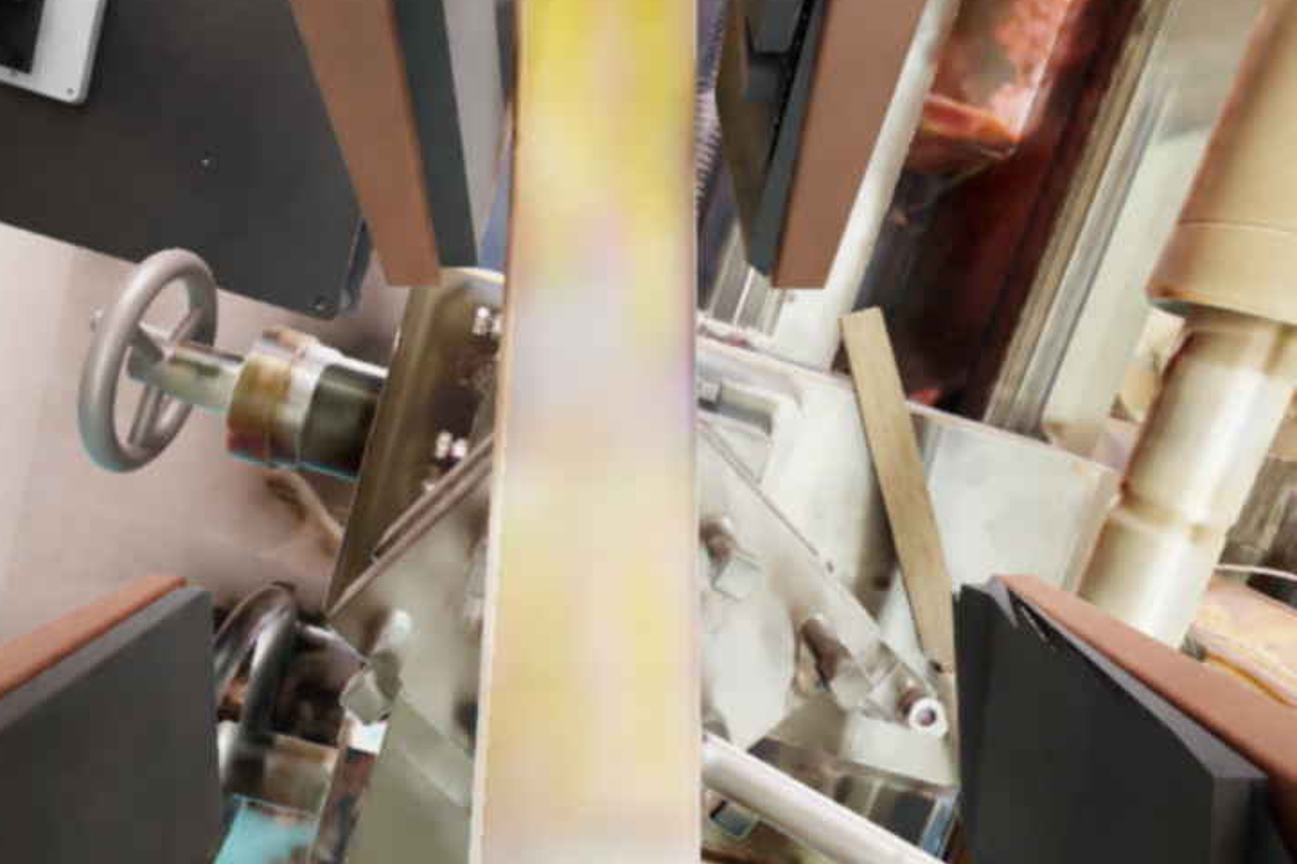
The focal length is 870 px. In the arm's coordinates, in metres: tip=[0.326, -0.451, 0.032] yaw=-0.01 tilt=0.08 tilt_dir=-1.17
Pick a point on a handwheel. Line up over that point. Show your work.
Handwheel: pixel (257, 430)
Where the gripper would land: (587, 661)
Offset right in the picture ≈ -0.177 m
Offset up in the picture ≈ -0.050 m, after correcting for the viewing angle (in raw pixels, the point is above the landing spot)
Picture right, in the arm's axes = (cos(yaw), sin(yaw)) = (cos(-0.01), sin(-0.01)) = (1.000, -0.010)
Picture up, in the arm's axes = (-sin(yaw), cos(yaw)) = (0.010, 1.000)
Move = offset right * picture right + offset up * picture up = -0.177 * (1.000, -0.010) + (-0.050) * (0.010, 1.000) = (-0.177, -0.048) m
Target = tip + move = (0.326, -0.451) + (-0.177, -0.048) = (0.149, -0.499) m
Length of the move = sqrt((-0.177)^2 + (-0.048)^2) = 0.183 m
Lined up before moving (within 0.02 m)? 0.183 >= 0.02, so no
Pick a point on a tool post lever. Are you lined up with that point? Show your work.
Tool post lever: pixel (827, 823)
Where the gripper would land: (587, 661)
Offset right in the picture ≈ 0.056 m
Offset up in the picture ≈ -0.084 m
Picture right, in the arm's axes = (cos(yaw), sin(yaw)) = (cos(-0.01), sin(-0.01)) = (1.000, -0.010)
Picture up, in the arm's axes = (-sin(yaw), cos(yaw)) = (0.010, 1.000)
Move = offset right * picture right + offset up * picture up = 0.056 * (1.000, -0.010) + (-0.084) * (0.010, 1.000) = (0.055, -0.085) m
Target = tip + move = (0.326, -0.451) + (0.055, -0.085) = (0.381, -0.536) m
Length of the move = sqrt(0.055^2 + (-0.085)^2) = 0.101 m
Lined up (within 0.02 m)? 0.101 >= 0.02, so no
